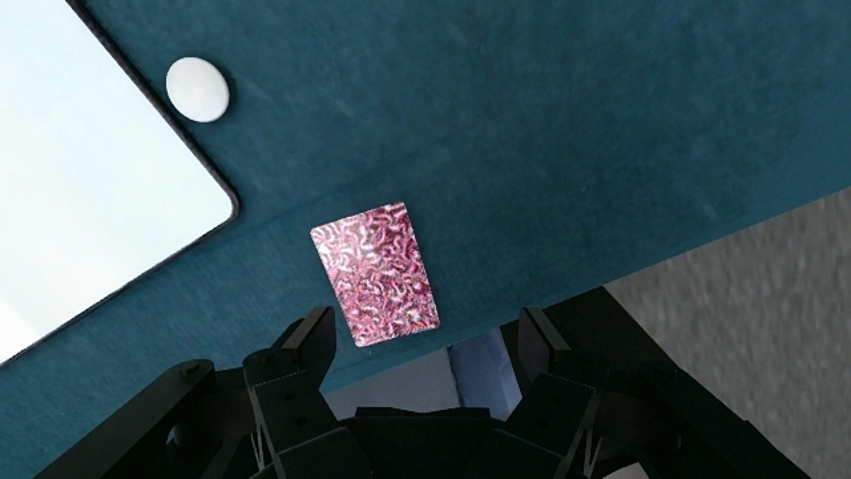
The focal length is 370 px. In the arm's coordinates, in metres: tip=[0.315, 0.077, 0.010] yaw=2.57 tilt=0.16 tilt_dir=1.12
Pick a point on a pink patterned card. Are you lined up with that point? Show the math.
Pink patterned card: pixel (390, 293)
Where the gripper would land: (425, 251)
Gap right in the picture ~ -0.023 m
Gap up in the picture ~ -0.029 m
Picture right, in the arm's axes = (cos(yaw), sin(yaw)) = (cos(2.57), sin(2.57)) = (-0.841, 0.541)
Picture up, in the arm's axes = (-sin(yaw), cos(yaw)) = (-0.541, -0.841)
Move = gap right * picture right + gap up * picture up = -0.023 * (-0.841, 0.541) + (-0.029) * (-0.541, -0.841) = (0.035, 0.012) m
Goal = tip + move = (0.315, 0.077) + (0.035, 0.012) = (0.350, 0.089) m
Distance to move = sqrt(0.035**2 + 0.012**2) = 0.037 m
Lined up (within 0.02 m)? 0.037 >= 0.02, so no
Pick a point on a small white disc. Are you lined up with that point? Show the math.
Small white disc: pixel (202, 84)
Where the gripper would land: (425, 251)
Gap right in the picture ~ -0.108 m
Gap up in the picture ~ 0.094 m
Picture right, in the arm's axes = (cos(yaw), sin(yaw)) = (cos(2.57), sin(2.57)) = (-0.841, 0.541)
Picture up, in the arm's axes = (-sin(yaw), cos(yaw)) = (-0.541, -0.841)
Move = gap right * picture right + gap up * picture up = -0.108 * (-0.841, 0.541) + 0.094 * (-0.541, -0.841) = (0.040, -0.137) m
Goal = tip + move = (0.315, 0.077) + (0.040, -0.137) = (0.355, -0.060) m
Distance to move = sqrt(0.040**2 + (-0.137)**2) = 0.143 m
Lined up (within 0.02 m)? 0.143 >= 0.02, so no
